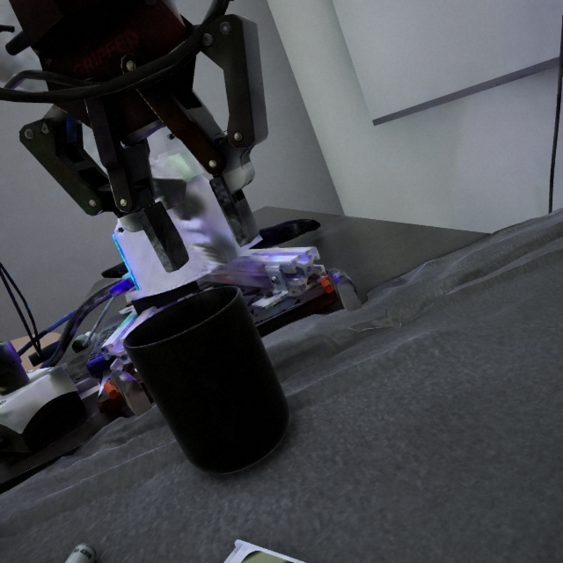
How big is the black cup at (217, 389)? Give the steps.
Physical size ≈ 12.7 cm
Edges: (174, 303), (254, 464)
Size in pixels = √((254 - 174)² + (464 - 303)²) = 180 px
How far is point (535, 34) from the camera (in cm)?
90.3
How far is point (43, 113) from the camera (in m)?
1.95
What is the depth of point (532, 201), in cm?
110.0
